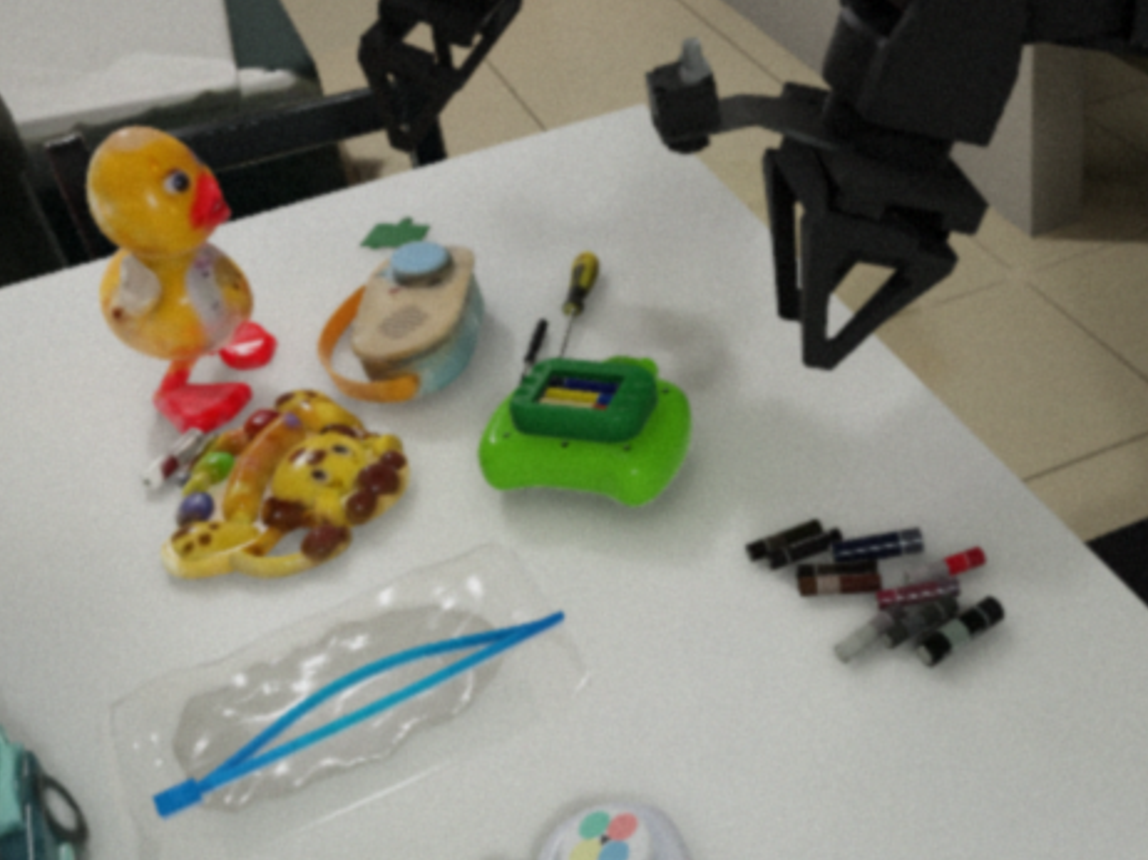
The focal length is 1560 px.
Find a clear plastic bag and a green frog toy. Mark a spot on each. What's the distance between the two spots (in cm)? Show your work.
Clear plastic bag: pixel (448, 652), depth ≈ 70.8 cm
Green frog toy: pixel (617, 458), depth ≈ 87.7 cm
Offset in the image plane ≈ 10.8 cm
Depth offset = 87.7 - 70.8 = 16.9 cm
Straight-line distance = sqrt(offset in the image plane^2 + depth offset^2) = sqrt(10.8^2 + 16.9^2) = 20.1 cm
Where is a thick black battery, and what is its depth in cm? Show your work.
Pixel: (985, 612)
Edge pixels: (919, 658), (1001, 604)
Apparent size = sqrt((1001 - 919)^2 + (658 - 604)^2) = 98 px
True size ≈ 5.1 cm
Distance from the camera = focal length * true size / apparent size = 1560 * 5.1 / 98 = 81.2 cm
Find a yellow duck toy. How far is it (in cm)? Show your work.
Pixel: (180, 205)
Edge pixels: (119, 130), (224, 424)
Apparent size = sqrt((224 - 119)^2 + (424 - 130)^2) = 312 px
True size ≈ 19.5 cm
Distance from the camera = focal length * true size / apparent size = 1560 * 19.5 / 312 = 97.5 cm
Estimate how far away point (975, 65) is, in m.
0.608
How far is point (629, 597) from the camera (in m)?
0.840
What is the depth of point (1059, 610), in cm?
79.4
